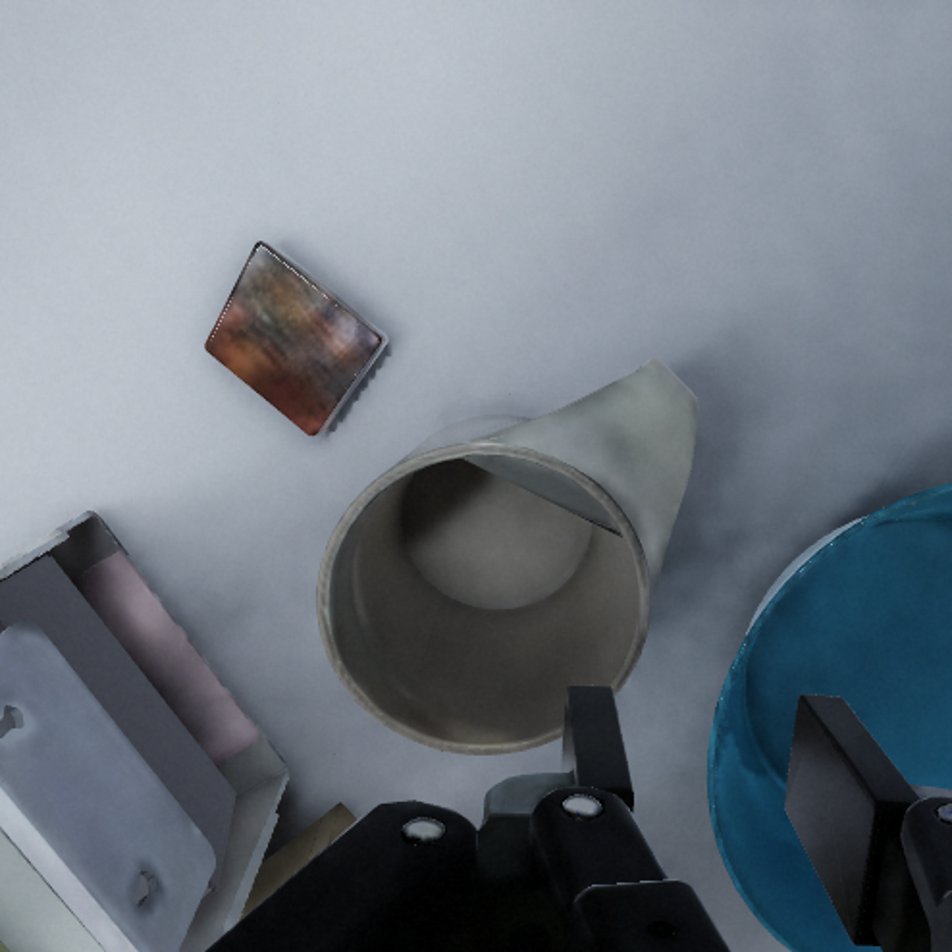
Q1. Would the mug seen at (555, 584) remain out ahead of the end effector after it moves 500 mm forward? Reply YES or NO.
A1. NO

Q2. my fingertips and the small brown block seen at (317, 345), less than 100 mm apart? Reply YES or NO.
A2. NO

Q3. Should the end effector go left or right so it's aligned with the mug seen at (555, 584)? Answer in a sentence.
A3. The mug seen at (555, 584) is positioned to the gripper's left.

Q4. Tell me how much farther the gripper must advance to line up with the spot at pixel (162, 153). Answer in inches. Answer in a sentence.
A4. In the pointing direction, the distance still to close between the jaws and the spot at pixel (162, 153) is 7.5 in.

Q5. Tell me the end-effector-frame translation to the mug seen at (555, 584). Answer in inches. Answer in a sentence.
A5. Move the gripper 0.7 in to the left, 1.2 in down and 7.4 in forward.

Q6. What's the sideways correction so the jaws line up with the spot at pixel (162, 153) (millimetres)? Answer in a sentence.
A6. Measured left/right from the fingertips, the spot at pixel (162, 153) sits 139 mm to the left.

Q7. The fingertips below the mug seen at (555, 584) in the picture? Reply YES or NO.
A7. YES.

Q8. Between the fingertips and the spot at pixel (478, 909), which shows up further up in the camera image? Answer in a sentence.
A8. The fingertips are further up in the camera image.

